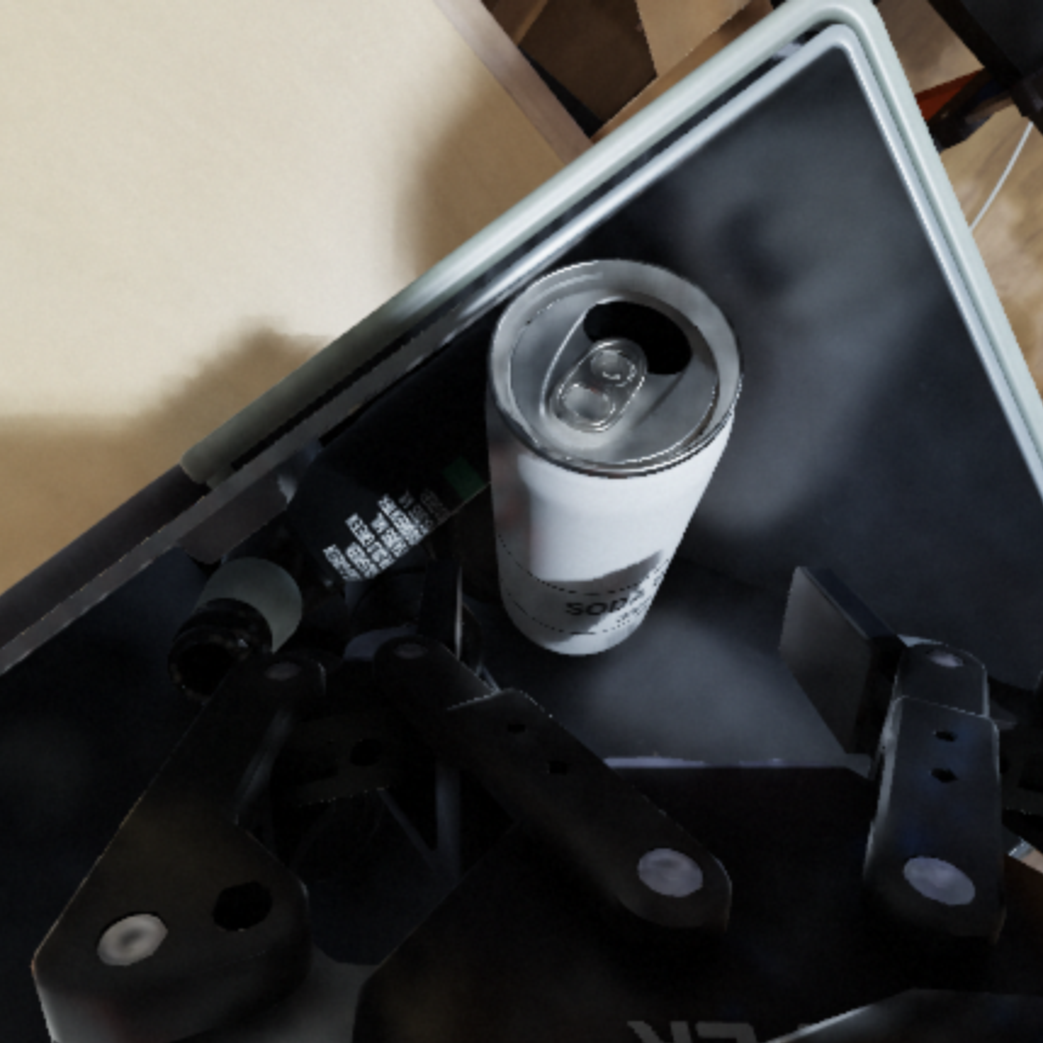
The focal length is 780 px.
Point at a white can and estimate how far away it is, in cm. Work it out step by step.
Position in the image: (592, 540)
Endpoints: (488, 455), (719, 455)
Span in the image = 719 - 488 = 231 px
True span ~ 5.2 cm
Distance = focal length * true span / span in the image = 780 * 5.2 / 231 = 17.6 cm
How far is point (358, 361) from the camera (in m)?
0.10
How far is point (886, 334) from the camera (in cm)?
13.4
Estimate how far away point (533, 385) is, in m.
0.17
